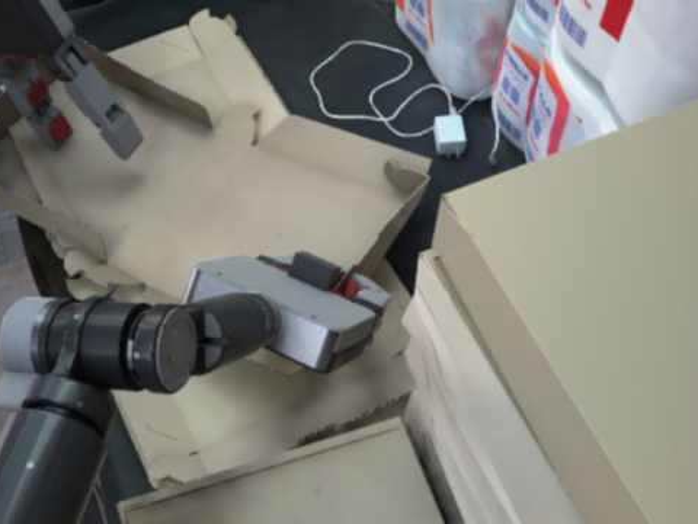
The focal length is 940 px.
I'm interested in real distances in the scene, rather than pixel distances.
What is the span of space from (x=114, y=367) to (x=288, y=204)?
1.823 feet

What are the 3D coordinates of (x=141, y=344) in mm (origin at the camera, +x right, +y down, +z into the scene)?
(-132, 52, 592)

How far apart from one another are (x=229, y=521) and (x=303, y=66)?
0.746 m

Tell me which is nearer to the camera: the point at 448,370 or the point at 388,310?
the point at 448,370

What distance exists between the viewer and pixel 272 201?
3.737 feet

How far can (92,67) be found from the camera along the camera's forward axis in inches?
41.37

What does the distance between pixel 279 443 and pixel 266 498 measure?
0.794 ft

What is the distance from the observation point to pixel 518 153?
1224mm

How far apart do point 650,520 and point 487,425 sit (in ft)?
0.466

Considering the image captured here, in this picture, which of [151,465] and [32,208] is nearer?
[151,465]

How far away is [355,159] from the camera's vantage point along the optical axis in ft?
3.752

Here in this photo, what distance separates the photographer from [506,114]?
1.202 metres

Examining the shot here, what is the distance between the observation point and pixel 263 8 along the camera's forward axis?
4.460 ft

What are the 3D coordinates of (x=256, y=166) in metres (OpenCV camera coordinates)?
(-0.117, -0.120, 1.177)

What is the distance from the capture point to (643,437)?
0.462 metres

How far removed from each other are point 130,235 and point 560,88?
552mm

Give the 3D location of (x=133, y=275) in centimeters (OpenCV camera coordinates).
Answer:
(-25.5, 1.6, 109.5)

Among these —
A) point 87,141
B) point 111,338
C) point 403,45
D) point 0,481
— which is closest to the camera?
point 0,481

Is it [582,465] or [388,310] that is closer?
[582,465]

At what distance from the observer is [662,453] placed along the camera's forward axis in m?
0.458

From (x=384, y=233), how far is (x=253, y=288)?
29.3cm

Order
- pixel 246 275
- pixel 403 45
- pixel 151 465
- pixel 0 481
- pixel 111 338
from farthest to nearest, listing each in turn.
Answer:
pixel 403 45
pixel 151 465
pixel 246 275
pixel 111 338
pixel 0 481

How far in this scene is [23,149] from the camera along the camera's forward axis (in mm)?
1181
